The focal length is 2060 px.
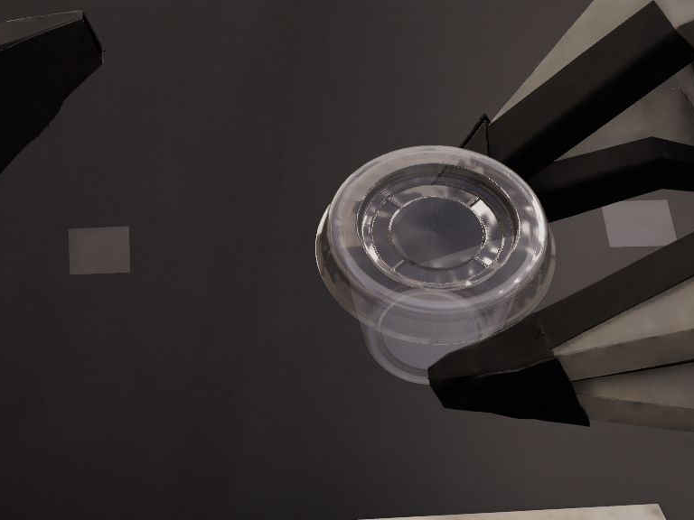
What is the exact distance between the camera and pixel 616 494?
0.581 meters

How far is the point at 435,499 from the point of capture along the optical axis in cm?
57.9

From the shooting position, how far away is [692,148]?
44.2 centimetres

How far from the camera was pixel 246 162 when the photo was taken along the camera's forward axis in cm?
66.2

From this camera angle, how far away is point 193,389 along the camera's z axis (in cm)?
60.3

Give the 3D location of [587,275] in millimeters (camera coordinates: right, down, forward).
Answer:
(74, 5, 633)

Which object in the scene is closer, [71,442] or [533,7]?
[71,442]

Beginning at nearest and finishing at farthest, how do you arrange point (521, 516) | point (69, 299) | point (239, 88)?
point (521, 516) < point (69, 299) < point (239, 88)

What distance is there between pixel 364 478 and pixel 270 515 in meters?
0.029

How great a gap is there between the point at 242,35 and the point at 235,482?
18.2 centimetres

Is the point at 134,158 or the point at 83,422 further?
the point at 134,158

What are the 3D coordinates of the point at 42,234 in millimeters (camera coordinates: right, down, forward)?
(-94, -8, 641)

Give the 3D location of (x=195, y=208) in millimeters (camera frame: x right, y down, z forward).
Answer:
(-48, -16, 648)

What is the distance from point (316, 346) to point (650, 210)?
0.119m

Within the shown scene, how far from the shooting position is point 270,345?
61.4 centimetres

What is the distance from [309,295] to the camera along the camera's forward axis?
626 mm

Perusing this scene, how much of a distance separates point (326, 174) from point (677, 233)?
11.3 centimetres

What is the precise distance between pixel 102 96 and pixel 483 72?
127mm

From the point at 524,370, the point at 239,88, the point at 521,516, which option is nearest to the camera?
the point at 524,370

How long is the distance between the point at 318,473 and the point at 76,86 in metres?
0.226

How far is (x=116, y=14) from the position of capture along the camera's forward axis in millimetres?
705

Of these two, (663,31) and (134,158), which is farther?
(134,158)

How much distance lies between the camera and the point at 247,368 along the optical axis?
0.608m
